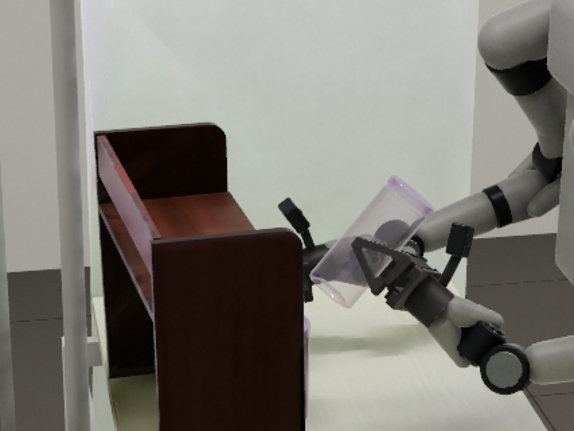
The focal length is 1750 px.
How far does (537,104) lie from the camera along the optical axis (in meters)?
2.50

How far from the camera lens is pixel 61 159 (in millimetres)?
1604

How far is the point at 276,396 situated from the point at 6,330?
0.62 m

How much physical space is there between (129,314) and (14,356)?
175.6 cm

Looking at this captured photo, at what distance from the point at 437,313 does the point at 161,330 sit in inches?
14.54

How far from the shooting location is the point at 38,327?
4357mm

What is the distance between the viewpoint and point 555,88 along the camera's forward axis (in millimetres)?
2487

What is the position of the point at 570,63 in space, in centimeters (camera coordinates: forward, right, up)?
(226.9, 36.8, 19.6)

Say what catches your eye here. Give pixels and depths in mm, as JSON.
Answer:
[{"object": "reddish-brown wooden desk shelf", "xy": [170, 213], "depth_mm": 2417}]

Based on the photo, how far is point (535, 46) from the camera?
94.87 inches

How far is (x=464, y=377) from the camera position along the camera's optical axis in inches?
101.29

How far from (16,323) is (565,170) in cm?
226.4

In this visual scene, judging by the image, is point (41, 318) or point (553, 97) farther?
point (41, 318)

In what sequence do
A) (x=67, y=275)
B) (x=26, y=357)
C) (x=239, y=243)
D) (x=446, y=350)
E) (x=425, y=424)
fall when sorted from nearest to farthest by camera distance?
1. (x=67, y=275)
2. (x=239, y=243)
3. (x=446, y=350)
4. (x=425, y=424)
5. (x=26, y=357)

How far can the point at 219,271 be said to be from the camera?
82.89 inches

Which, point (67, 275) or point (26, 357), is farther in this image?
point (26, 357)

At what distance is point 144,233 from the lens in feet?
6.99

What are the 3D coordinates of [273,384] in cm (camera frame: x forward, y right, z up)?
(218.8, -1.7, -21.1)
